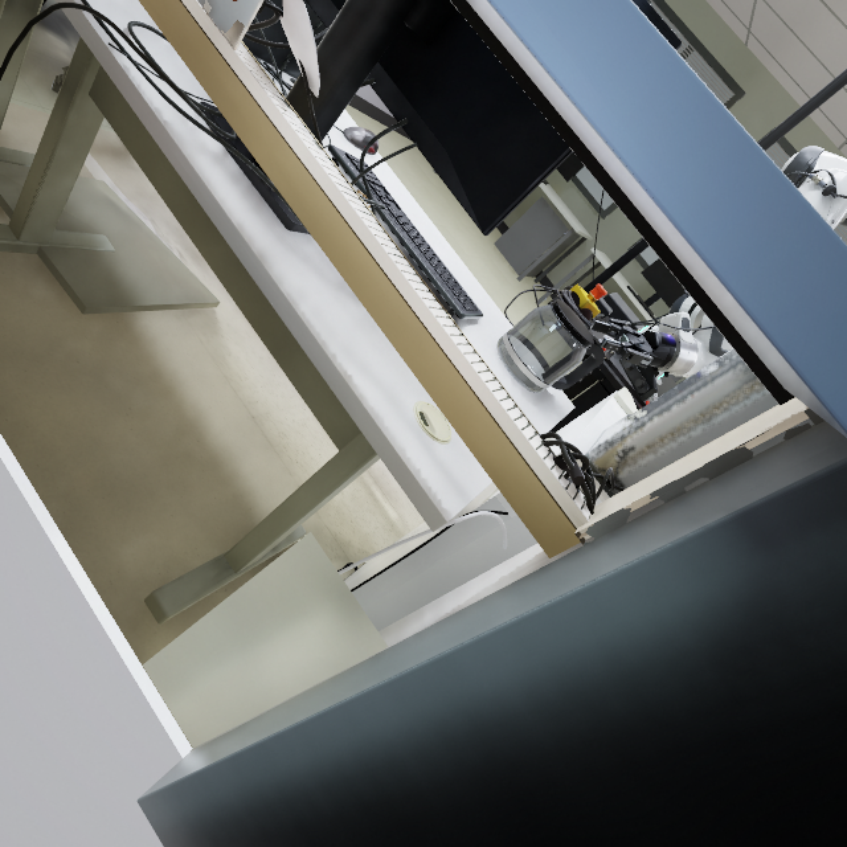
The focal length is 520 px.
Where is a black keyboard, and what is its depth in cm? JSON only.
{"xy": [397, 220], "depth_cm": 105.9}
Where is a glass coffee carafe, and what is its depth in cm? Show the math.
Location: (520, 348)
Edge pixels: (516, 380), (583, 322)
Size in pixels = √((583 - 516)² + (380 - 322)²) = 89 px
True size ≈ 18.2 cm
Distance from the camera = focal length × true size / size in pixels = 520 × 18.2 / 89 = 106.3 cm
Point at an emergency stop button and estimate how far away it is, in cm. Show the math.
Location: (590, 309)
Edge pixels: (577, 308), (600, 285)
Size in pixels = √((600 - 577)² + (308 - 285)²) = 33 px
True size ≈ 9.2 cm
Distance from the camera = focal length × true size / size in pixels = 520 × 9.2 / 33 = 145.0 cm
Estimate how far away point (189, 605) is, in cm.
103.4
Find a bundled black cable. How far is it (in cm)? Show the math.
Location: (573, 470)
Edge pixels: (553, 432), (595, 497)
Size in pixels = √((595 - 553)² + (497 - 432)²) = 77 px
True size ≈ 8.0 cm
Distance from the camera = focal length × true size / size in pixels = 520 × 8.0 / 77 = 54.0 cm
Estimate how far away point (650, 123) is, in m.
0.276
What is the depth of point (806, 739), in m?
0.367
